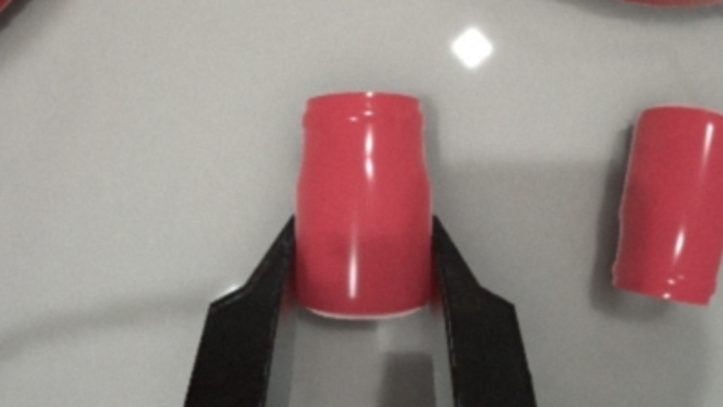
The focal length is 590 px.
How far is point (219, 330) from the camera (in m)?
0.09
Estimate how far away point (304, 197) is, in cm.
11.1
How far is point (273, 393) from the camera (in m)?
0.08
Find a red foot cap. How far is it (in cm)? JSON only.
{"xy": [355, 214], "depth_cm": 10.5}
